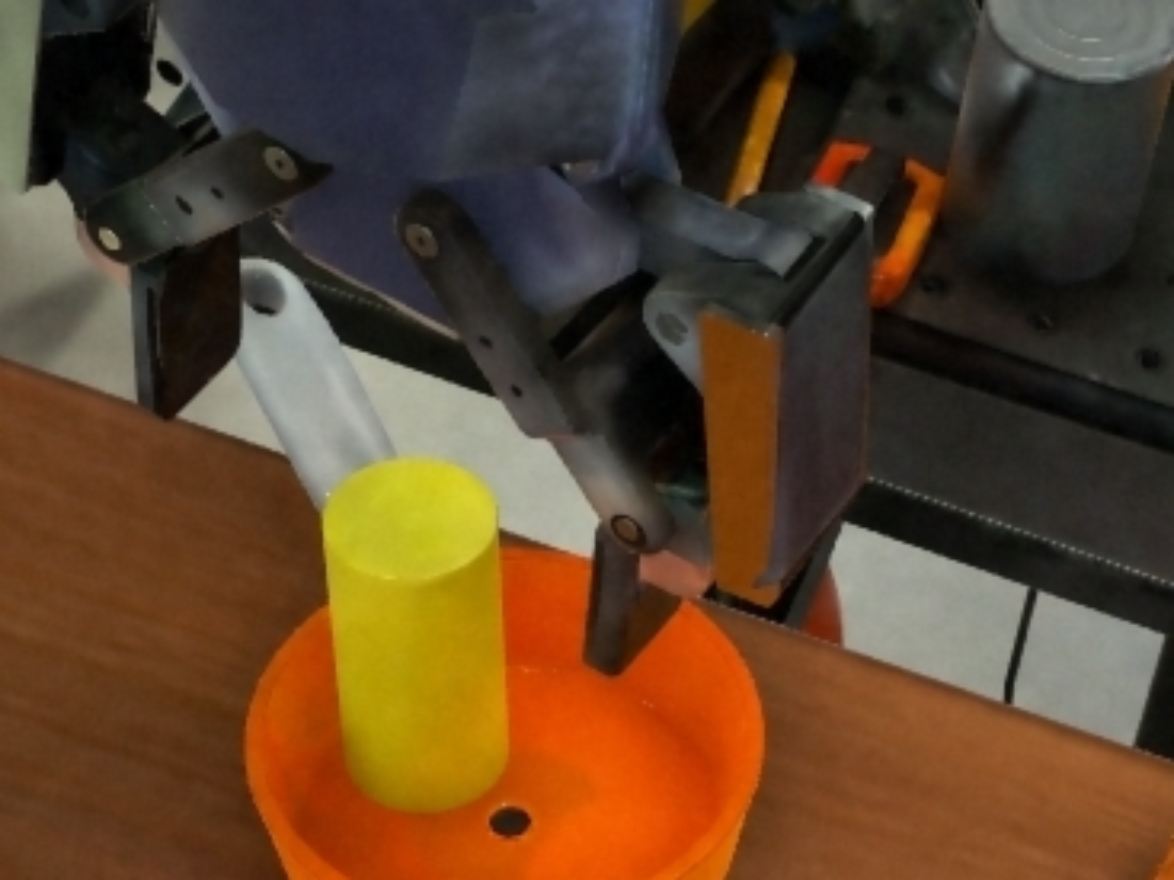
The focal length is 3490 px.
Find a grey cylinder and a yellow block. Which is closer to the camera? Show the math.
Grey cylinder: at (1034, 206), depth ≈ 75.7 cm
Yellow block: at (414, 632), depth ≈ 59.0 cm
Compare the depths: 59.0 < 75.7
Closer: yellow block
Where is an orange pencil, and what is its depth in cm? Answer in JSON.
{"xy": [740, 180], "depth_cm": 79.2}
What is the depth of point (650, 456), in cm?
54.4
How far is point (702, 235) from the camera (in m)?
0.501
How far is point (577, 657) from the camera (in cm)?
64.8
